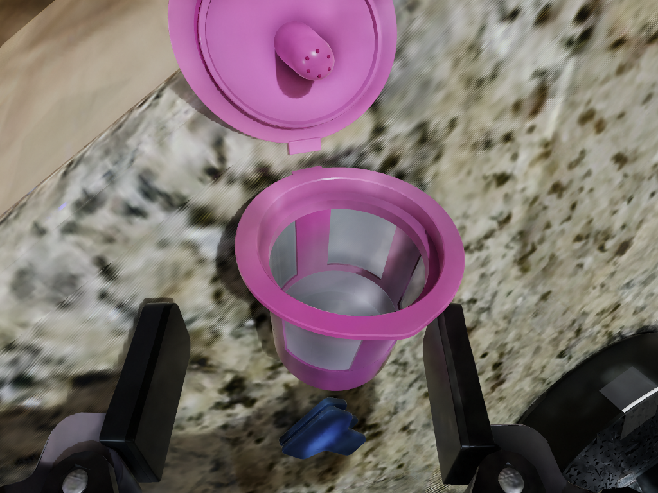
the blue clip near (308, 436)-the pink cup near (331, 316) closer to camera = pink cup
est. distance the pink cup near (331, 316) to the blue clip near (308, 436) (cm) = 10.7
larger camera distance the spot at pixel (227, 240) or the spot at pixel (213, 47) = spot at pixel (227, 240)
the spot at pixel (315, 74) distance from viewpoint (cm) = 9.8
the spot at pixel (419, 201) z distance from camera (cm) = 12.1
the spot at pixel (190, 156) distance from the spot at pixel (315, 74) (cm) = 3.8
depth to the spot at pixel (190, 156) (cm) = 11.6
depth to the spot at pixel (598, 422) (cm) = 23.6
